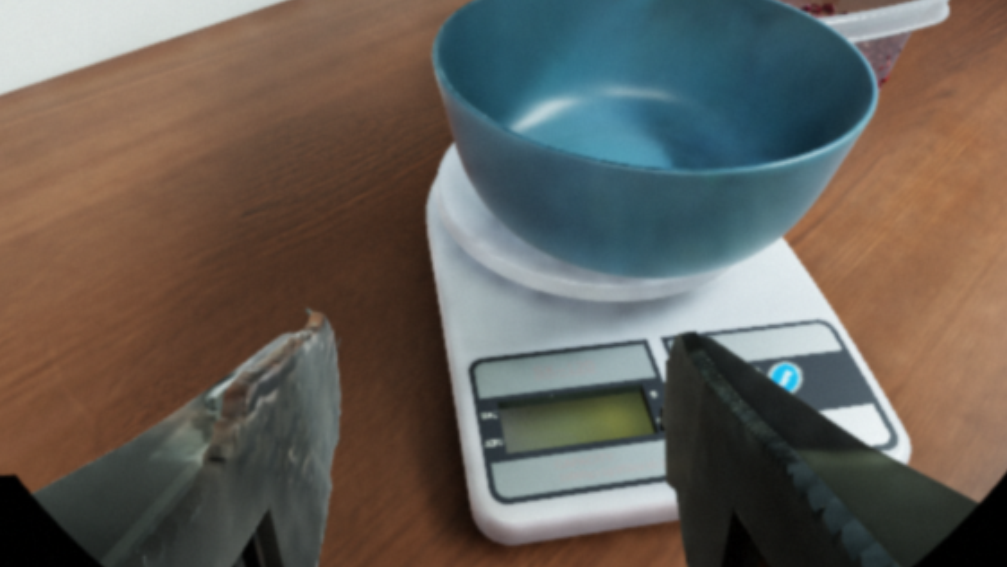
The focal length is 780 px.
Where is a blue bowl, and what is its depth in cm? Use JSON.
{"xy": [679, 119], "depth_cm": 38.1}
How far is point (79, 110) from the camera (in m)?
0.460
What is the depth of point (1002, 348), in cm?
32.5
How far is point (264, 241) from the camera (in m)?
0.369
